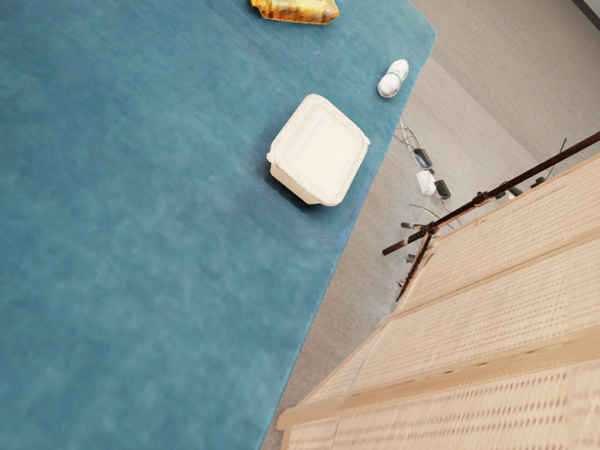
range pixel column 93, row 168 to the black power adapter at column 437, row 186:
1827 millimetres.
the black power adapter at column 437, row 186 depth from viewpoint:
2156 millimetres.
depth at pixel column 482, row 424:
778 millimetres.
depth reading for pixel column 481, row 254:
1518 millimetres.
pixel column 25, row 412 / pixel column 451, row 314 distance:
1043 millimetres.
